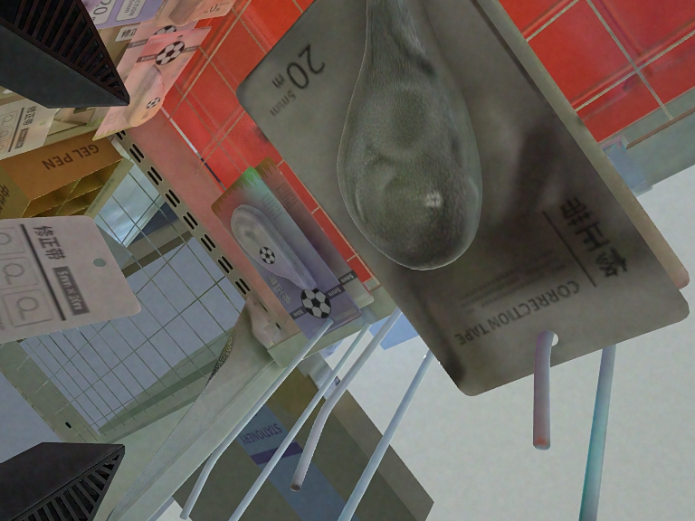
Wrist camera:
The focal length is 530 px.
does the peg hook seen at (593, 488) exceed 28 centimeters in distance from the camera no
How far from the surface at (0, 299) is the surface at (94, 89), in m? 0.154
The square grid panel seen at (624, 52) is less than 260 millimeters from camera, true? no
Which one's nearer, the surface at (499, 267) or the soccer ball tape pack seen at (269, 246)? surface at (499, 267)
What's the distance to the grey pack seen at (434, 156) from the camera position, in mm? 178
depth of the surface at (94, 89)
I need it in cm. 15.0
